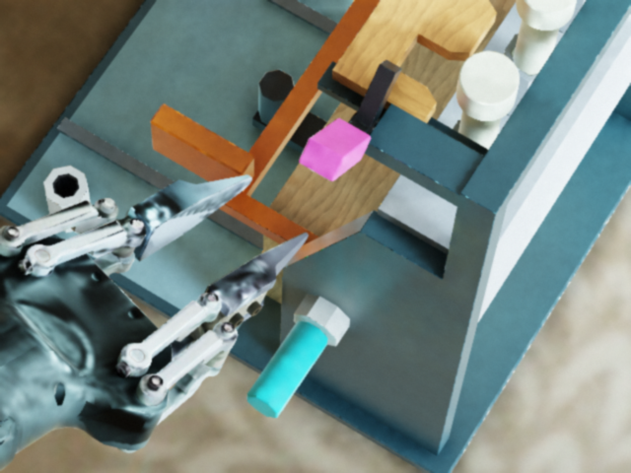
Distance of the cyan pin @ 289,365 relative to point 261,34?
a: 26.7 cm
b: 18.2 cm
c: 39.3 cm
Answer:
a: 26.7 cm
So how far away from us is the white cylinder @ 480,74 in this picture?
a: 45.7 cm
b: 96.6 cm
Answer:
b: 96.6 cm
distance from camera to the cyan pin @ 289,365?
a: 183.0 cm
b: 293.6 cm
c: 114.1 cm
Answer:
c: 114.1 cm
Distance, the white cylinder @ 480,74 to point 407,447?
a: 34.0 cm
b: 72.4 cm
c: 16.0 cm
d: 7.5 cm
Answer:
a: 34.0 cm
camera to point 261,34 distance pls
a: 134.6 cm
b: 61.2 cm
c: 296.0 cm
d: 650.8 cm
Answer:
a: 134.6 cm
